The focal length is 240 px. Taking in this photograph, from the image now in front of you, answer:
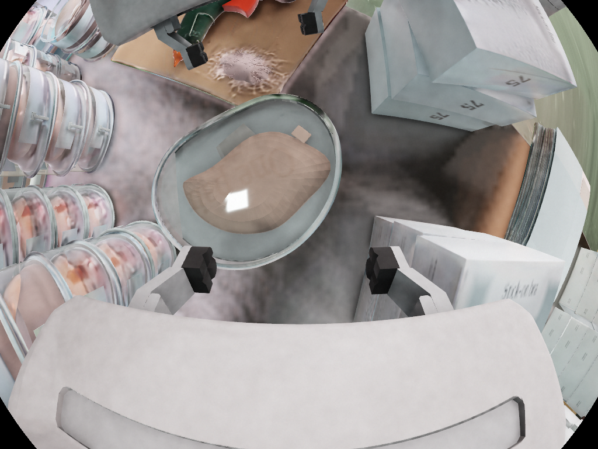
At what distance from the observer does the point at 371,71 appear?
0.260m

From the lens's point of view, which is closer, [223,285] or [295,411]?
[295,411]

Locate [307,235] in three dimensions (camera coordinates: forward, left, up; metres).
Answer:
(0.180, -0.006, -0.008)

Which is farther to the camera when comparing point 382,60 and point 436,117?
point 436,117

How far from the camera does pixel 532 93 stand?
134 millimetres

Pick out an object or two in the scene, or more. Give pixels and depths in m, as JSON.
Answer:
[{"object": "clear container", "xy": [260, 165], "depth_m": 0.172}, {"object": "box", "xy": [403, 43], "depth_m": 0.163}]

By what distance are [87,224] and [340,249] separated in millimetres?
359

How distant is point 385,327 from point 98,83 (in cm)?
52.6

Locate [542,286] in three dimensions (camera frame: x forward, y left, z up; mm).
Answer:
(111, -190, -49)

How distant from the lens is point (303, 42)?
0.260 meters

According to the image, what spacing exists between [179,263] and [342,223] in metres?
0.235

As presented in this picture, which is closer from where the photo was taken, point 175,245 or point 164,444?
point 164,444

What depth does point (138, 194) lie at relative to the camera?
29.9 centimetres

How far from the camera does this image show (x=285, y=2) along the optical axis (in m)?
0.242

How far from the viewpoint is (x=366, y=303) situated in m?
0.283

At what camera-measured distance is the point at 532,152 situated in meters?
0.272

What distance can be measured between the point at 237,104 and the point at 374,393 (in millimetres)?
316

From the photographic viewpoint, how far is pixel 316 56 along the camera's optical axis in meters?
0.271
